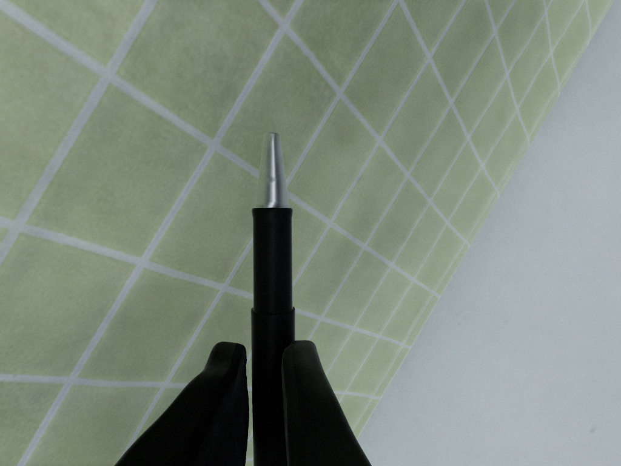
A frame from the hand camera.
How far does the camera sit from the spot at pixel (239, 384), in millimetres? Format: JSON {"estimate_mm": 77}
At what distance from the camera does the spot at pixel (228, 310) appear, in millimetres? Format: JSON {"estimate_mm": 178}
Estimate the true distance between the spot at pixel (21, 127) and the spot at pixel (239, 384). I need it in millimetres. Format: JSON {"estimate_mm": 84}
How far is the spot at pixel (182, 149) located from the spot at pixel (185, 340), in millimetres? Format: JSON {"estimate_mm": 81}
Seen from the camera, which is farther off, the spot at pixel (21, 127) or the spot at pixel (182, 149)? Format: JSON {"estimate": "spot at pixel (182, 149)"}
